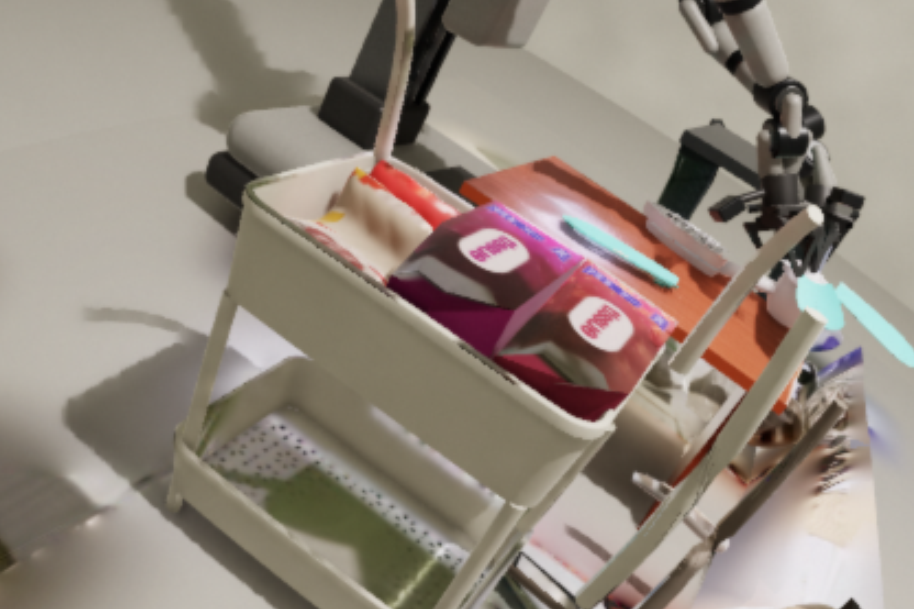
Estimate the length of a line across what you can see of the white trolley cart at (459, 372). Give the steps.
True span ≈ 35.9 cm
Endpoints: (243, 209), (584, 467)
Span in the image = √((584 − 243)² + (467 − 209)²) = 428 px
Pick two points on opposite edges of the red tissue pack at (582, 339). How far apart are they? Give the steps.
True span ≈ 10.7 cm
Endpoints: (538, 307), (639, 379)
Span in the image = √((639 − 538)² + (379 − 307)²) = 124 px
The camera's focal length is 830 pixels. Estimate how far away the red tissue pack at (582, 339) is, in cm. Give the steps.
Distance from the camera = focal length × true span / span in the image = 830 × 10.7 / 124 = 71.6 cm
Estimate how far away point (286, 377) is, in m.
1.024
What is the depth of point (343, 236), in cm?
77.1
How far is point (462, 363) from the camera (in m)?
0.646
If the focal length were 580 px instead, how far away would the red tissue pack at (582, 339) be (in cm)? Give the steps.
Distance from the camera = focal length × true span / span in the image = 580 × 10.7 / 124 = 50.0 cm
